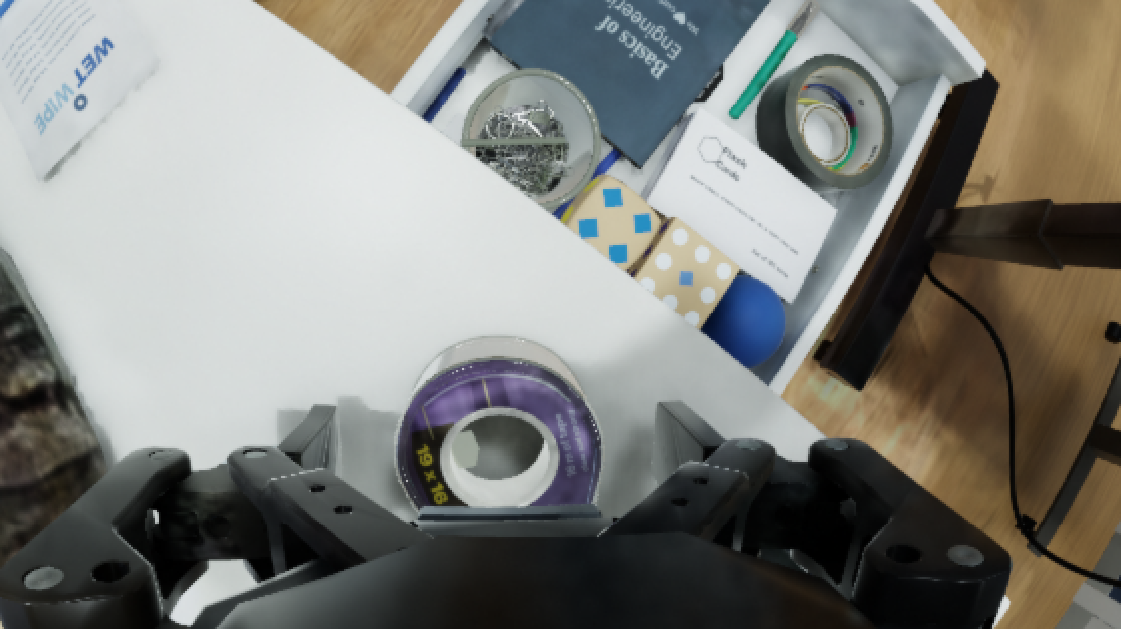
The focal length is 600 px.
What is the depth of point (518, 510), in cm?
9.2
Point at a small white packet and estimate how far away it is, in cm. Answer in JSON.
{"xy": [70, 36], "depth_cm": 15.9}
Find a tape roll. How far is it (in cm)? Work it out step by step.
Position in the image: (524, 389)
Endpoints: (398, 426), (597, 417)
Size in the image = √((597 − 398)² + (426 − 417)²) = 199 px
Actual size ≈ 4.9 cm
Depth = focal length × actual size / size in the image = 600 × 4.9 / 199 = 14.8 cm
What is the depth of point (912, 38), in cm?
35.0
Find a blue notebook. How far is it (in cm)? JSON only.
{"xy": [606, 20], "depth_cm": 37.9}
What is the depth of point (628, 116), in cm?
38.5
